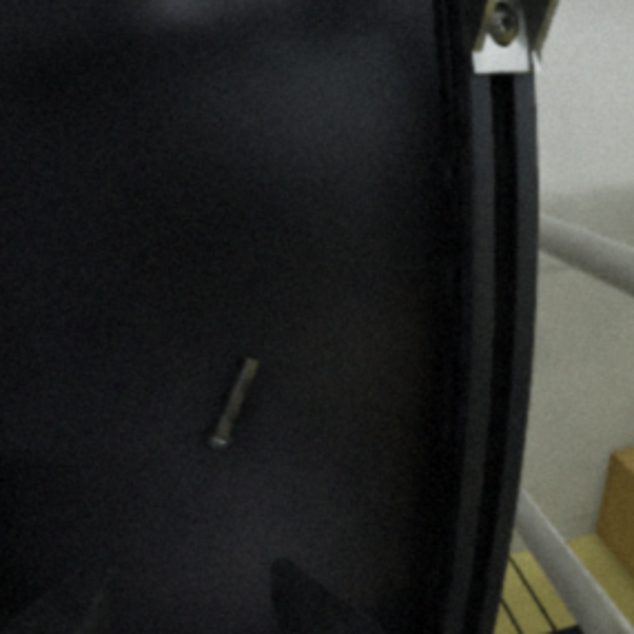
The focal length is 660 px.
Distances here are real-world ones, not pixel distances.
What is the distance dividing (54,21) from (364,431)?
14.5 centimetres

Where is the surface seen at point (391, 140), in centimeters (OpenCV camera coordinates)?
(2.0, -4.6, 16.9)

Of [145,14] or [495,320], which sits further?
[495,320]

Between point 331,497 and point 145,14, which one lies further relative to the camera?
point 331,497

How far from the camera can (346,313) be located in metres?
0.183

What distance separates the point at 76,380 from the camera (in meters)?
0.177

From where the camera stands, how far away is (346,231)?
6.90 inches

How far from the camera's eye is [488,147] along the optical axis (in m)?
0.154

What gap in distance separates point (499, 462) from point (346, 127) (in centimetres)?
10.7

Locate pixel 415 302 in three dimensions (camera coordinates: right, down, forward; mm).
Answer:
(28, -4, 185)

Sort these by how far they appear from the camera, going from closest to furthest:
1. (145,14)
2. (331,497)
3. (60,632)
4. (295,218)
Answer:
(60,632)
(145,14)
(295,218)
(331,497)

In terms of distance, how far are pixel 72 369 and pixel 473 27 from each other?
0.138 m

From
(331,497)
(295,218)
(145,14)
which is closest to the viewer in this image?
(145,14)

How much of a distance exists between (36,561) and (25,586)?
0.044ft

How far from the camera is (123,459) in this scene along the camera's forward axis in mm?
187

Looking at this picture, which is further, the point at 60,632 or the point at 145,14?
the point at 145,14

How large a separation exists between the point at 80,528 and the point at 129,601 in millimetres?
35

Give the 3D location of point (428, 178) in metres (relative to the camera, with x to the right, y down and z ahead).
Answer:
(0.031, -0.037, 0.174)

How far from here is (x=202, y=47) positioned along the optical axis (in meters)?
0.154

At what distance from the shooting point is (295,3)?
15.4cm

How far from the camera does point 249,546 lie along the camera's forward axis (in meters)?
0.203

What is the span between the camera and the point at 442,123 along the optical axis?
169mm
